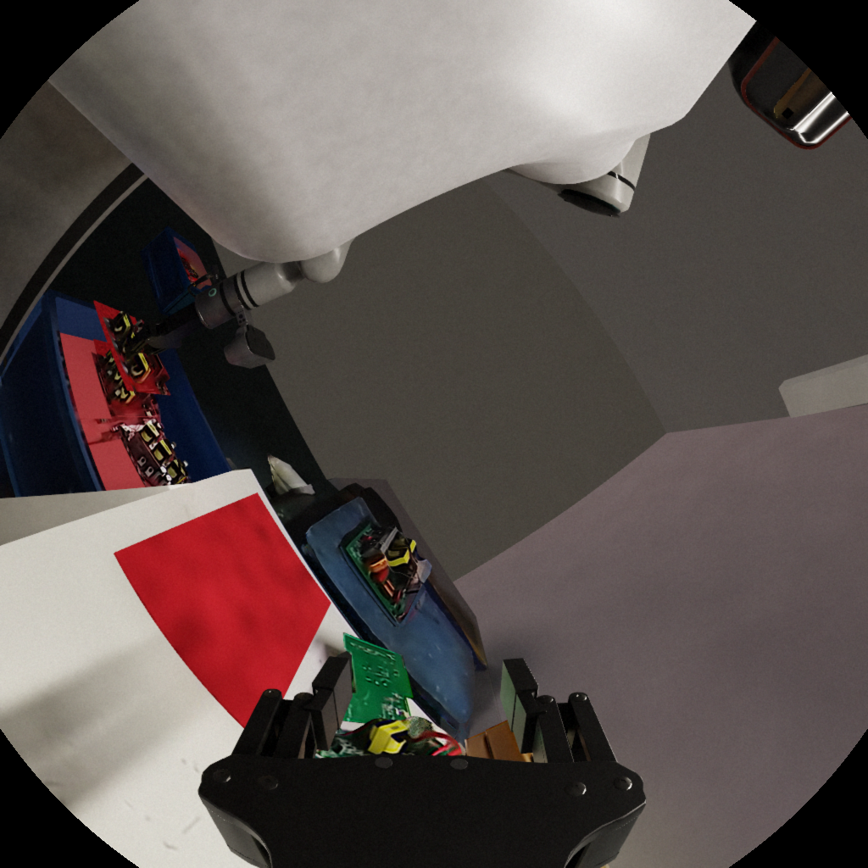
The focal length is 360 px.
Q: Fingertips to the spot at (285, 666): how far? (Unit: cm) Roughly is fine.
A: Around 14 centimeters.
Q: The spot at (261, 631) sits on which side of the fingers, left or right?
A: Left.
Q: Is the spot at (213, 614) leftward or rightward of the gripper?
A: Left.
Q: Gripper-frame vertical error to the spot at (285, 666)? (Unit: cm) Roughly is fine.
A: The up/down move of the end effector in its own frame that lines it up with the spot at (285, 666) is 6 centimeters down.
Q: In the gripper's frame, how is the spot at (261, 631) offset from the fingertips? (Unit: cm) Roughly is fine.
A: Left: 11 centimeters / down: 3 centimeters / forward: 9 centimeters.
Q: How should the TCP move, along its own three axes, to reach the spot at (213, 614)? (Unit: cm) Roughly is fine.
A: Left: 13 centimeters / down: 1 centimeter / forward: 6 centimeters.
